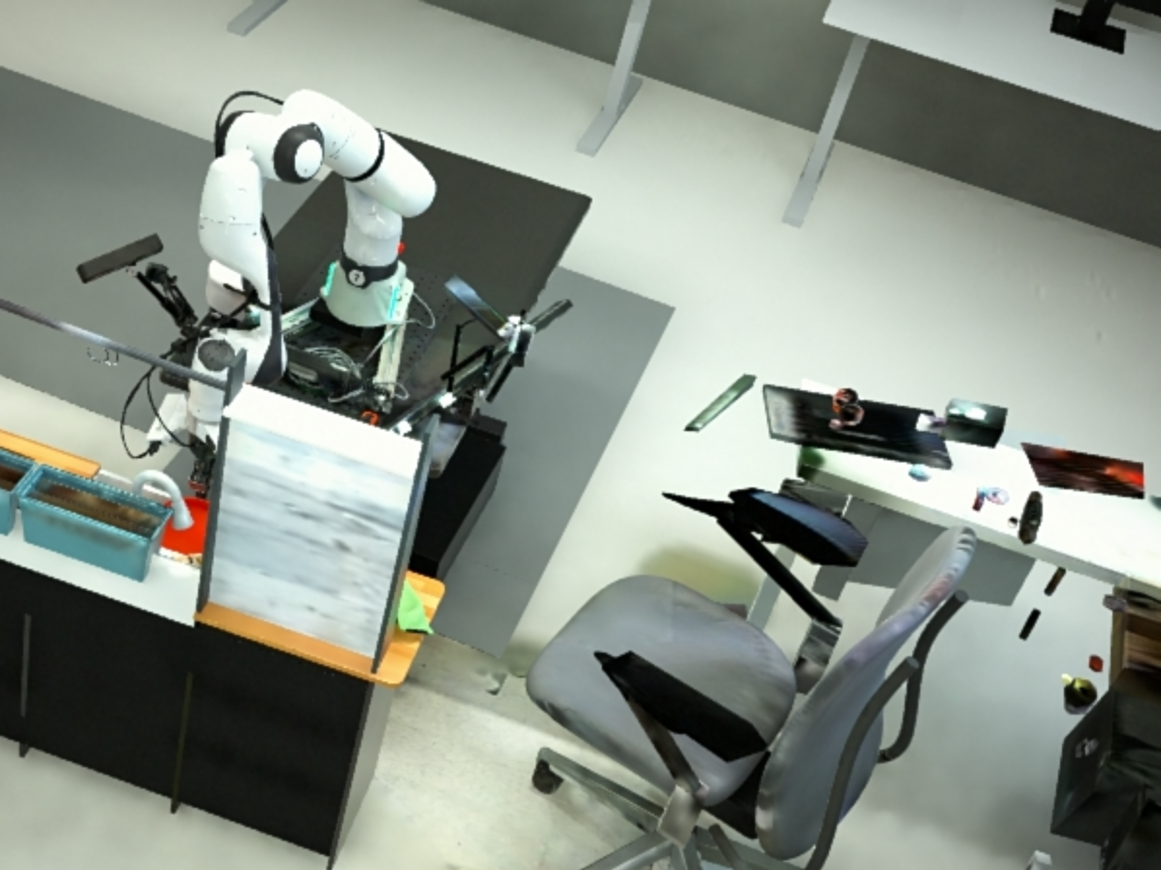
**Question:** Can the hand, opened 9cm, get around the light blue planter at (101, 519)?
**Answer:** Nope.

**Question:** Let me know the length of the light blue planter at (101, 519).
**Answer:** 27cm.

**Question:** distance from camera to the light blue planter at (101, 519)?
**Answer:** 299cm.

